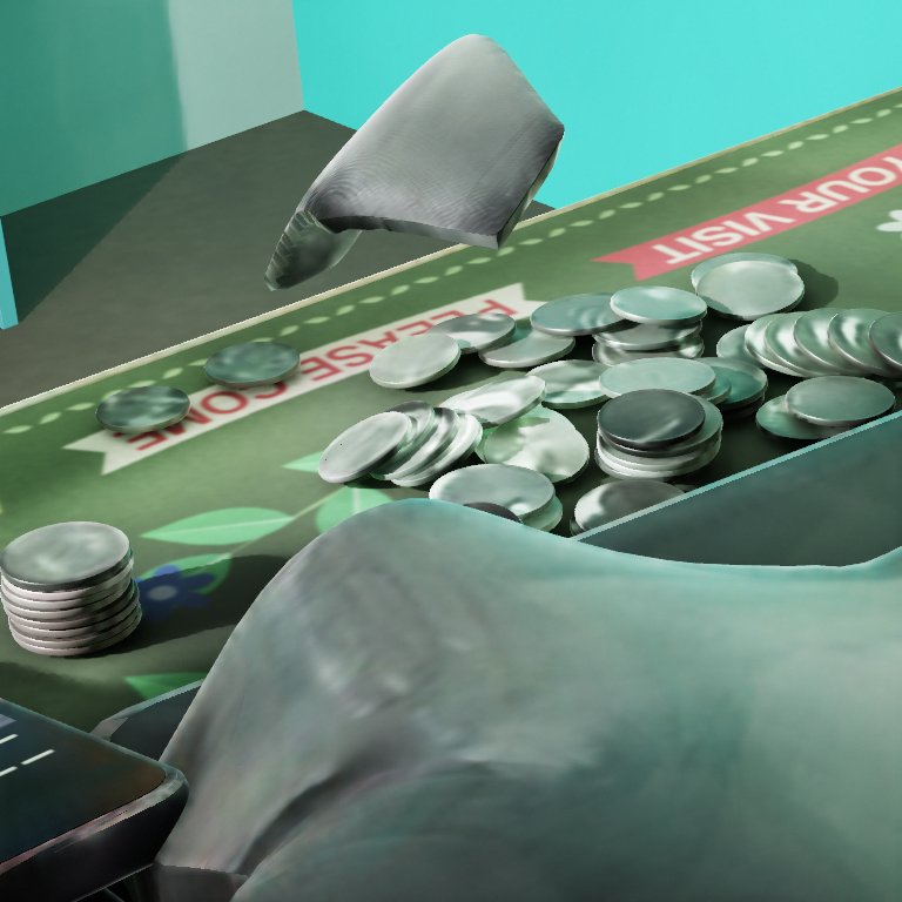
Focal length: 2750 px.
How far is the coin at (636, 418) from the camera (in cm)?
56.5
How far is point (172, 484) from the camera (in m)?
0.580
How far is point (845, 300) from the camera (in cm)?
63.4
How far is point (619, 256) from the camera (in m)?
0.668
